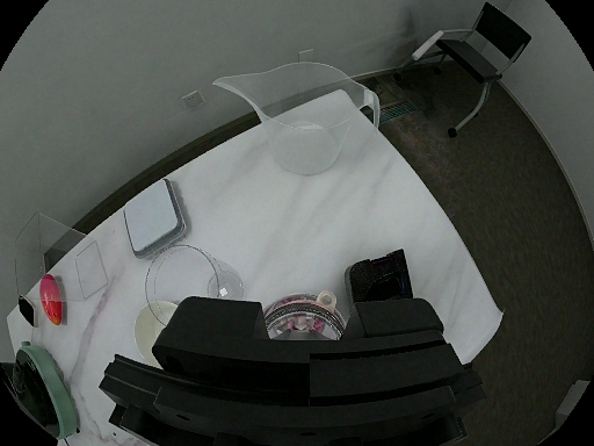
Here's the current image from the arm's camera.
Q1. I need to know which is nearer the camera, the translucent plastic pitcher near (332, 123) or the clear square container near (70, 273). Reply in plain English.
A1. Between the translucent plastic pitcher near (332, 123) and the clear square container near (70, 273), the lens is nearest to the clear square container.

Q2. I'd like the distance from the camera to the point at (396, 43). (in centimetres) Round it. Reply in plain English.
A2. The point at (396, 43) lies at roughly 119 centimetres from the camera.

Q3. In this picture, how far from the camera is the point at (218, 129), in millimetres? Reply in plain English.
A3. Along the camera's viewing axis, the point at (218, 129) is 1250 millimetres out.

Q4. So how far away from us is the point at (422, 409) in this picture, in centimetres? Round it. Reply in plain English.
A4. The point at (422, 409) lies at roughly 2 centimetres from the camera.

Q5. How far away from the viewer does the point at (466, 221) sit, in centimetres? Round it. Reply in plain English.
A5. Along the camera's viewing axis, the point at (466, 221) is 113 centimetres out.

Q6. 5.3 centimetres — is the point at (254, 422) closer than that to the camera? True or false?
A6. True

